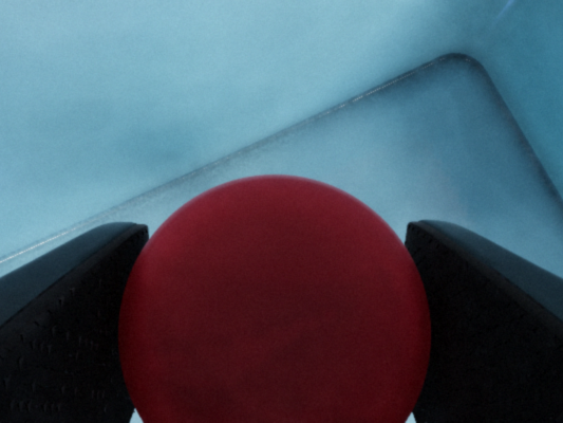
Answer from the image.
### Distance of pixel (420,83) from the lens in inches? Just the number.
6.6

### camera to pixel (142,48) distance pls
(Unit: inches) Just the number.
3.8

### Is pixel (136,98) or pixel (216,153) the nearer one?
pixel (136,98)

### Which one is more distant from the lens: pixel (93,263) or pixel (476,207)?
pixel (476,207)

### Please estimate how far pixel (93,263) lies from pixel (39,80). (Unit: inches) Just the number.
2.0

### Estimate depth: pixel (39,80). (Unit: inches) Just the number.
3.6

### Between pixel (420,83) and pixel (136,98), what's the distance in inches? Just the number.
3.8

